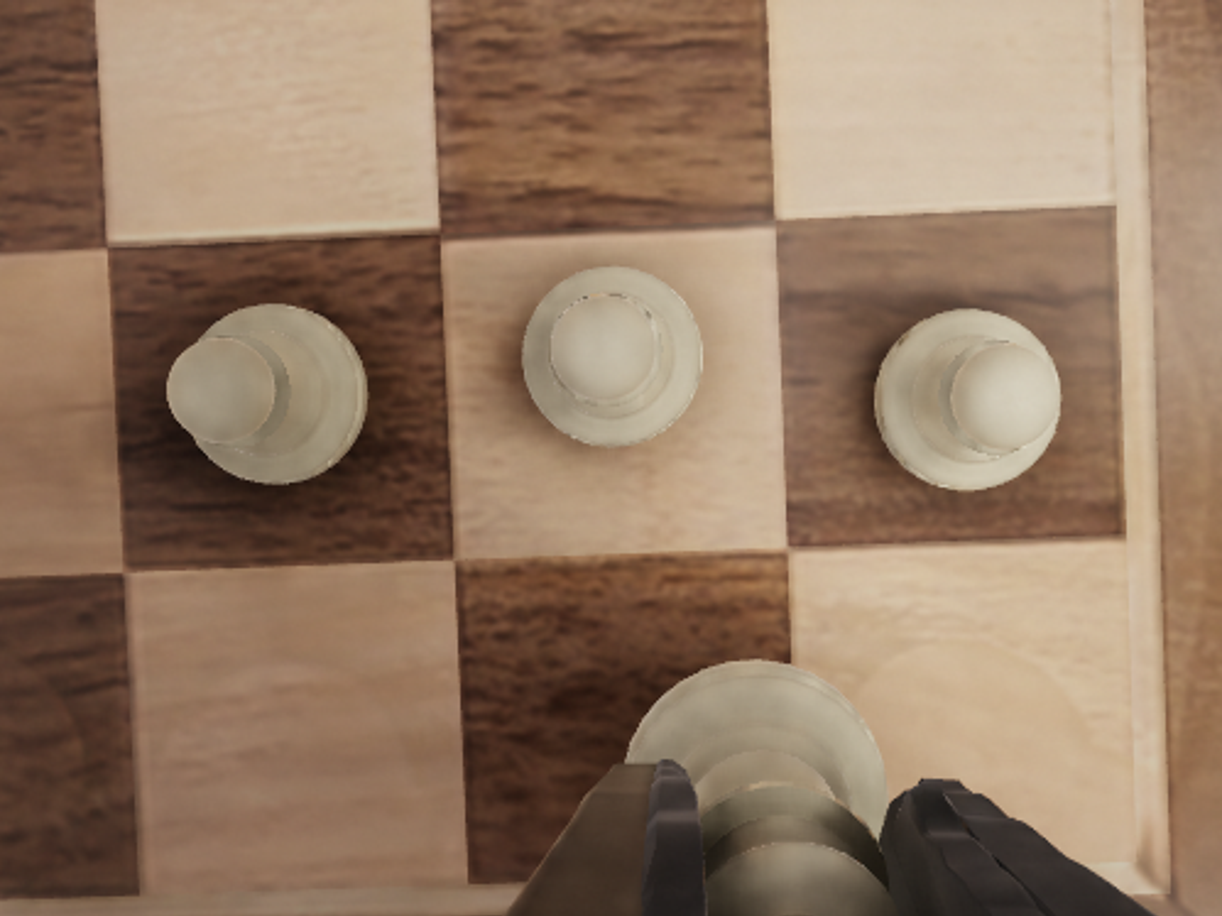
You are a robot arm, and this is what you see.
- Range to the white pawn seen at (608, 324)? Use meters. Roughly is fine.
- I'd say 0.14 m.
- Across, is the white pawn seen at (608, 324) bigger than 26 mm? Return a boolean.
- False
